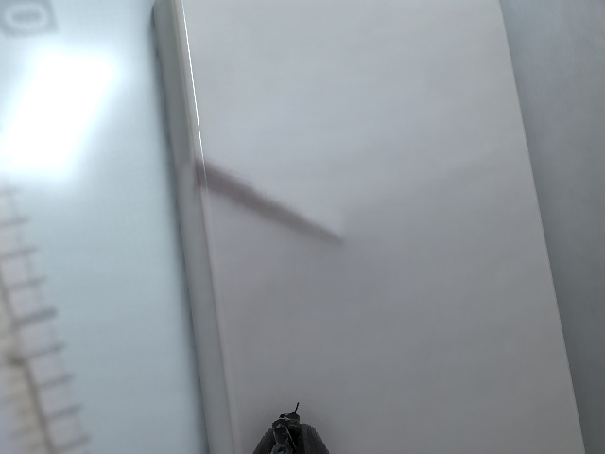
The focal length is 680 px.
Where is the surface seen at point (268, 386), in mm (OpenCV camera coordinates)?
(-5, 24, 105)

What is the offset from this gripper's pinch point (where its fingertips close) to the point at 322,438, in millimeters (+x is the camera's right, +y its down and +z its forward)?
(5, 0, 8)

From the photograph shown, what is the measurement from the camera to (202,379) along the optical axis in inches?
4.40

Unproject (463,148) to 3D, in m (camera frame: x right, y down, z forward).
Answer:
(0.031, -0.015, 0.130)

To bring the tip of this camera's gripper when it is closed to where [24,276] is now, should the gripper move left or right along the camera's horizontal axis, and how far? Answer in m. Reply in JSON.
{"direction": "left", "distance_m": 0.041}

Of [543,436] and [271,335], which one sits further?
[543,436]

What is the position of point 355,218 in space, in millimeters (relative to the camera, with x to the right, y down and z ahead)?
(9, -2, 117)

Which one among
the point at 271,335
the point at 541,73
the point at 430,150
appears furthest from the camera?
the point at 541,73

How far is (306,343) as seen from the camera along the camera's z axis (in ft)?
0.357

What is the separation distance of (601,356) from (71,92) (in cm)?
12.8

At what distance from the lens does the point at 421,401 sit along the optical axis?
0.382 feet

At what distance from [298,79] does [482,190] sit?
0.138 ft

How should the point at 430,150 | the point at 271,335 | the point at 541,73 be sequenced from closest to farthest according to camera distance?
the point at 271,335
the point at 430,150
the point at 541,73

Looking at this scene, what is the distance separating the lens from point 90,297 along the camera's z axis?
0.108 m

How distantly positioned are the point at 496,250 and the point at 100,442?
0.078 m

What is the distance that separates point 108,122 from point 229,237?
1.18 inches

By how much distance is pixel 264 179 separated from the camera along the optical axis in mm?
110

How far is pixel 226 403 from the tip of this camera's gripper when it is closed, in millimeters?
13

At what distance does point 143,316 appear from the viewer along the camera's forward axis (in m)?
0.112

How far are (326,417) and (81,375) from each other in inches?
1.53

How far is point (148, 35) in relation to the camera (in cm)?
12.1

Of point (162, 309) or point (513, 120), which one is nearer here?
point (162, 309)

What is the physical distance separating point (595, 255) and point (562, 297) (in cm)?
1.6

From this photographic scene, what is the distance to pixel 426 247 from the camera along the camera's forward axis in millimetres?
122

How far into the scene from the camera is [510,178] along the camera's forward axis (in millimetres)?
134
